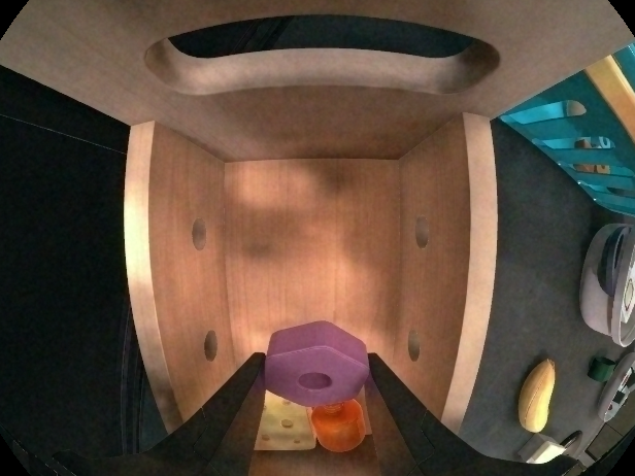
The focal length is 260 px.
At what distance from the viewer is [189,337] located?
87 millimetres

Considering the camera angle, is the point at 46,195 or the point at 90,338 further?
the point at 90,338

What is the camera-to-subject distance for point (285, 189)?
0.430ft

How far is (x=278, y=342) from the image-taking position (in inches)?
3.22

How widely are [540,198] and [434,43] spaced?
14.1 centimetres

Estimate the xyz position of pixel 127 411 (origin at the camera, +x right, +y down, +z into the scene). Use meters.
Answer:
(-0.158, 0.144, 0.138)

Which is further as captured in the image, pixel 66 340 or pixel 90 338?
pixel 90 338

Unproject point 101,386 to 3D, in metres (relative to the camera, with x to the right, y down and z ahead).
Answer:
(-0.171, 0.118, 0.128)

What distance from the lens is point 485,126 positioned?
62mm

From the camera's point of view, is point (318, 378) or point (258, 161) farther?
point (258, 161)

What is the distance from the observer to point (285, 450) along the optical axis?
12.7 centimetres

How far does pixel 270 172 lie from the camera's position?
13.1 cm

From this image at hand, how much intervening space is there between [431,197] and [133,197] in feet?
0.339

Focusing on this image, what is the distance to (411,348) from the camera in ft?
0.368

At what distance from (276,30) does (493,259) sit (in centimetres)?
18.1

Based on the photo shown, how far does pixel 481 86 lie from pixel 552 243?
0.183 metres

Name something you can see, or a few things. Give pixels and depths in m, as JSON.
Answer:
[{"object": "yellow banana", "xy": [534, 405], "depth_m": 0.128}]

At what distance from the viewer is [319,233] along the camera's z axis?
0.133 meters
